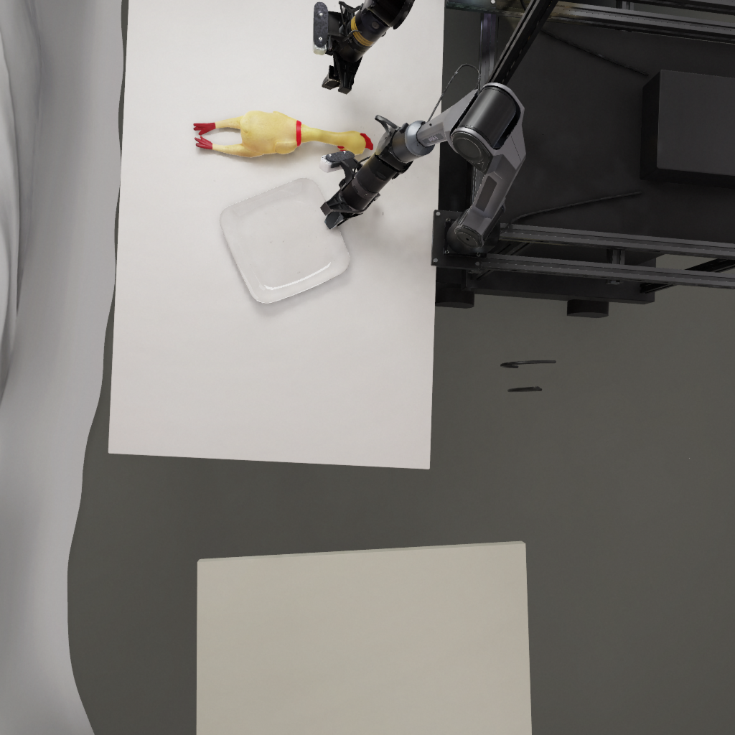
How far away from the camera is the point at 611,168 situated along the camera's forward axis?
1.303 m

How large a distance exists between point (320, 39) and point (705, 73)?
0.979 metres

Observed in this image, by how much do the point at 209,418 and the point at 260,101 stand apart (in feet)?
2.295

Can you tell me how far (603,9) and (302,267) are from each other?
0.940m

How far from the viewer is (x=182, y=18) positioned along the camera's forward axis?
3.953 feet

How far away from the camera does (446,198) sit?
182.1 centimetres

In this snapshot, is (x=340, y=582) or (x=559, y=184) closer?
(x=340, y=582)

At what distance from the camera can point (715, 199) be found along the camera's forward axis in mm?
1324

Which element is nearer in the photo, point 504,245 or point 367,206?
point 367,206

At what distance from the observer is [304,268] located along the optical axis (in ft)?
3.894

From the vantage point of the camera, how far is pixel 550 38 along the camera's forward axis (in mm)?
1303

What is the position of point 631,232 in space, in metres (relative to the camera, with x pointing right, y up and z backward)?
(0.624, 0.320, -1.301)

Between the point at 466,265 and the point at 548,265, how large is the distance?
7.78 inches

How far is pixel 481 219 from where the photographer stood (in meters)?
1.013

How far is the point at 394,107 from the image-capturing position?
48.64 inches

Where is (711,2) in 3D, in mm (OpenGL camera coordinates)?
(826, 876, -1319)

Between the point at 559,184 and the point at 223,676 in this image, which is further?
the point at 559,184
